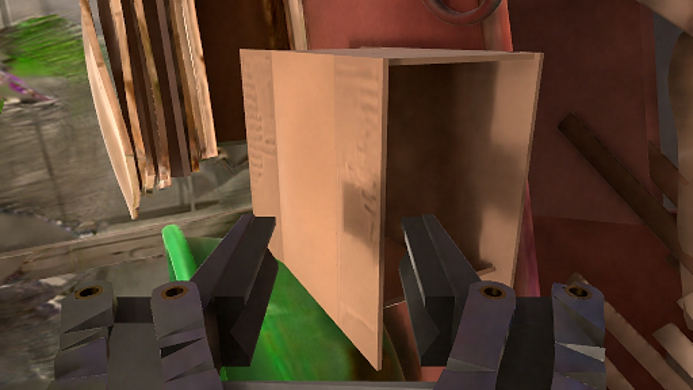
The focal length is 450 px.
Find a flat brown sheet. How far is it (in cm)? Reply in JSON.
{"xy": [103, 111], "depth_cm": 40.0}
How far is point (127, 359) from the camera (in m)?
0.104
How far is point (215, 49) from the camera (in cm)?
40.3
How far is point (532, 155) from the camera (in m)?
0.650
